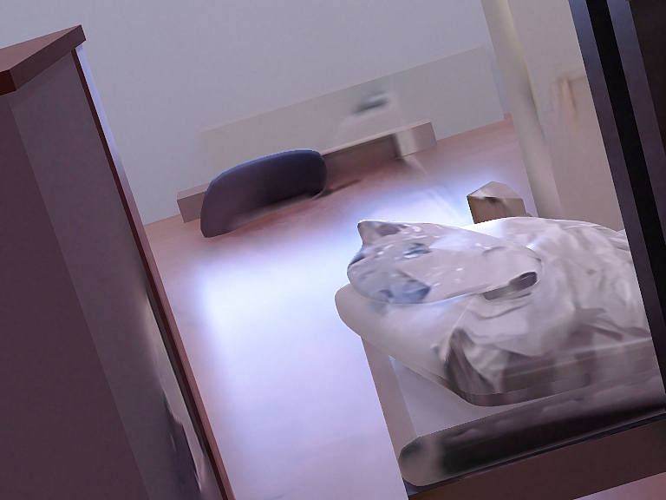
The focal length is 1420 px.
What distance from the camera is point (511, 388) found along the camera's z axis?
1.312 m

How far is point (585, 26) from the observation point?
86.6 cm

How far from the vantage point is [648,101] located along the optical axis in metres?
0.776

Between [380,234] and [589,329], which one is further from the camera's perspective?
[380,234]

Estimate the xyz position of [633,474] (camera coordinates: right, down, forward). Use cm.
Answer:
(28.3, 21.1, 134.0)

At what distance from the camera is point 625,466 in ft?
4.387

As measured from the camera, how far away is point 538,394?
131.6 cm

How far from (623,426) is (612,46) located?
0.573 meters

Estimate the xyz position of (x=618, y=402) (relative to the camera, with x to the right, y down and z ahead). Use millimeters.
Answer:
(267, 142, 1328)

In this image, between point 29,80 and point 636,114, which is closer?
point 636,114

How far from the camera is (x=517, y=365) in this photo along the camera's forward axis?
1.316 m

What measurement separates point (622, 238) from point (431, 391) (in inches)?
10.74

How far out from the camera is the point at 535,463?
1331 millimetres

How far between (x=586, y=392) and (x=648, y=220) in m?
0.486

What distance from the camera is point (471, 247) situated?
1.499 m

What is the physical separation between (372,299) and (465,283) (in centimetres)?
11.3

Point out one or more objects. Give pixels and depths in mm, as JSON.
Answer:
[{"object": "plastic bags", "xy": [398, 254], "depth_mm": 1532}]
